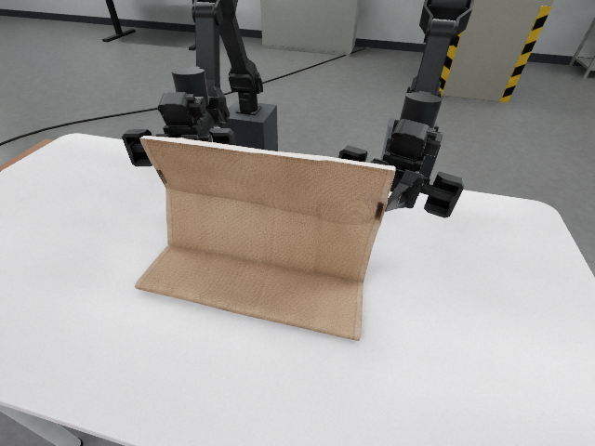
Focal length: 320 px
viewer distance to the brown folded sheet at pixel [261, 215] - 50 cm
farther from camera (pixel [206, 322] vs pixel [141, 434]) - pixel [206, 322]
pixel [235, 39] vs pixel [502, 402] nearer - pixel [502, 402]
